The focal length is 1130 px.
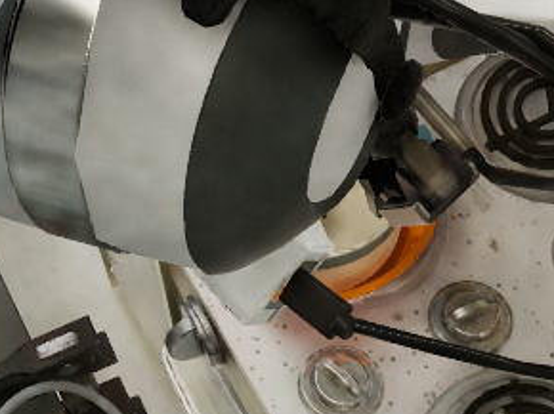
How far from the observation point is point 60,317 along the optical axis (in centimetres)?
137.0

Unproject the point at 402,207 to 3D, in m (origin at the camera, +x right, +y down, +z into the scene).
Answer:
(0.052, 0.000, 0.479)

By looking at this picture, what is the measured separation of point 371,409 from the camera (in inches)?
27.23

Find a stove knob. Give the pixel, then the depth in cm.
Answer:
[339,380], 68.8 cm

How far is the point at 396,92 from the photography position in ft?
0.931

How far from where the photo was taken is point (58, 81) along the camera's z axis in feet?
0.820

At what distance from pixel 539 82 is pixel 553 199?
89 millimetres

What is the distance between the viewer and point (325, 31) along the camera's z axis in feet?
0.834

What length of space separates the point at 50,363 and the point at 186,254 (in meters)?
0.233

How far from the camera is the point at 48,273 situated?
1403mm

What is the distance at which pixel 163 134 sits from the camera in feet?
0.807

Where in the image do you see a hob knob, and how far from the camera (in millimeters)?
[461, 311], 709 millimeters

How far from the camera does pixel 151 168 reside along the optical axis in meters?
0.250

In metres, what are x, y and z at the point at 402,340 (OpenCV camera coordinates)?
(0.040, 0.043, 0.365)
